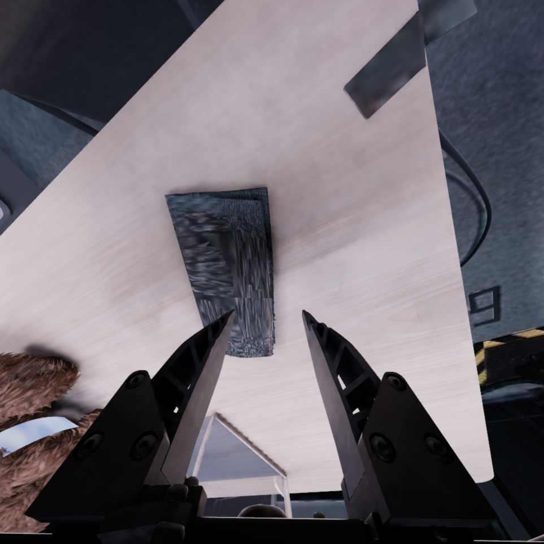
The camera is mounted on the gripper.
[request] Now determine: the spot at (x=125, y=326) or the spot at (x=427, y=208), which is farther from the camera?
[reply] The spot at (x=125, y=326).
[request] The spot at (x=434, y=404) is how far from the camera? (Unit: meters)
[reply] Approximately 0.208 m.
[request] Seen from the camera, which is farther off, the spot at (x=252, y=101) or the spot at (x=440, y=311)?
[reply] The spot at (x=440, y=311).
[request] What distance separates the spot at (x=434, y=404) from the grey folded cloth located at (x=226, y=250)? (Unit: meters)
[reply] Approximately 0.289 m.
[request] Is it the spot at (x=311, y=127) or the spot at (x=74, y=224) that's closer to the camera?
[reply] The spot at (x=311, y=127).
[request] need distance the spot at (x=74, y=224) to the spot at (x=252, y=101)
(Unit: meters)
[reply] Approximately 0.176 m.
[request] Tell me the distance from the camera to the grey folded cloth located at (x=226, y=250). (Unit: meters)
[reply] Approximately 0.133 m.
